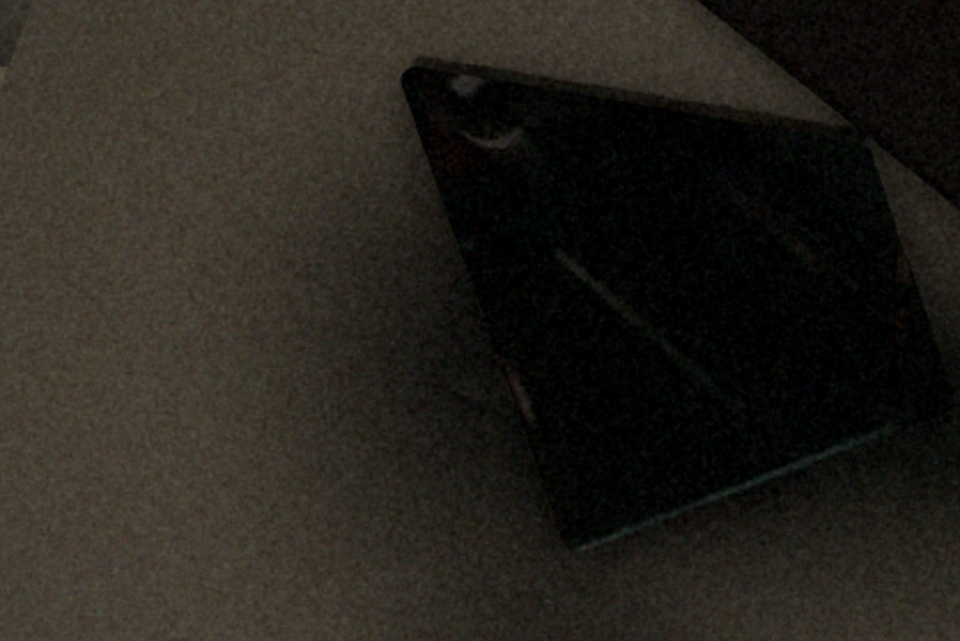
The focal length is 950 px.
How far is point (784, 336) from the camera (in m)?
0.283
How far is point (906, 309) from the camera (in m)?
0.280
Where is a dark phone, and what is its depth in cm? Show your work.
Position in the image: (784, 263)
Edges: (482, 315), (879, 174)
Size in the image = sqrt((879 - 482)**2 + (315 - 174)**2) = 421 px
Actual size ~ 13.1 cm
Depth = focal length * actual size / size in the image = 950 * 13.1 / 421 = 29.6 cm
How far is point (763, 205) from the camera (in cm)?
29.8
